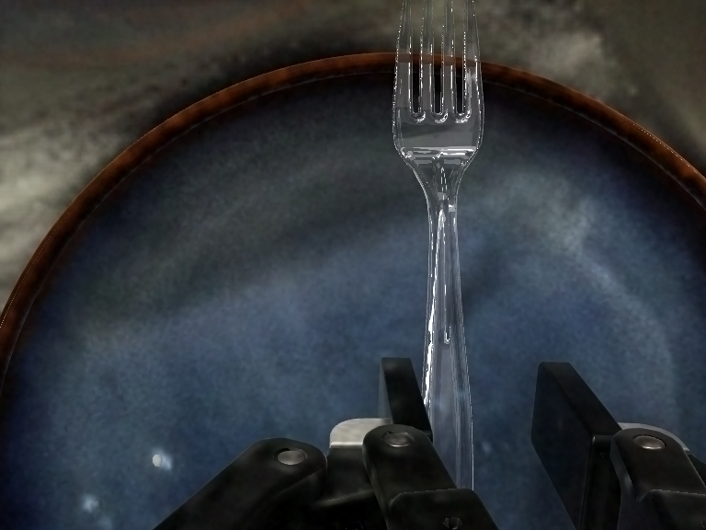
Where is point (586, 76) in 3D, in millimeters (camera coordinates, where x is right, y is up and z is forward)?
(77, 61, 236)

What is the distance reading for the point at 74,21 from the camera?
0.608 ft

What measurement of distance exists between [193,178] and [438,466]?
12.8 centimetres

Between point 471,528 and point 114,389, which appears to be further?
point 114,389

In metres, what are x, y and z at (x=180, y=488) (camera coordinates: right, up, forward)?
(-0.045, -0.058, 0.188)

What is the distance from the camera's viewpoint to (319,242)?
0.21 meters

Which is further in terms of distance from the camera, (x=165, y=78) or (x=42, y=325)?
(x=165, y=78)

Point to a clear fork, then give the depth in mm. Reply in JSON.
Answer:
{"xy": [435, 164], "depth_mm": 208}

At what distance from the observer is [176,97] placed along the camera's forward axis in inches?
8.67

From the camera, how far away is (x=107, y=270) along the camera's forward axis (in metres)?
0.20

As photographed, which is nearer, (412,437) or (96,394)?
(412,437)

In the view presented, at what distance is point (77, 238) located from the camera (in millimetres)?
199

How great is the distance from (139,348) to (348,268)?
0.206 ft

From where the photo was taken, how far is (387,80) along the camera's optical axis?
220mm

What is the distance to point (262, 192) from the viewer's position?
8.51 inches

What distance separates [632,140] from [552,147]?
0.02m

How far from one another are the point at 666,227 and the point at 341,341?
0.10 meters

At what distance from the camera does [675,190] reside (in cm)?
20.9
